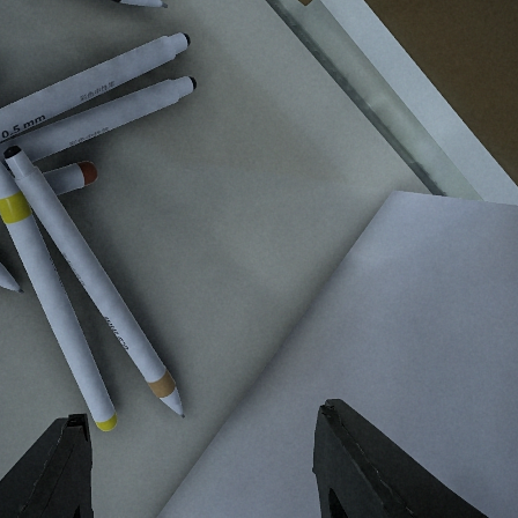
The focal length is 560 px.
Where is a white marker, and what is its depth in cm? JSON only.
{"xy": [68, 326], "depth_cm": 21.5}
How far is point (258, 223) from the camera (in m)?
0.254
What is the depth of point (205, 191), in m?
0.243
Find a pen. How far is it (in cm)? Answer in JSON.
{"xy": [35, 180], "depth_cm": 19.4}
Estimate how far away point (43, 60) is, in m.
0.214
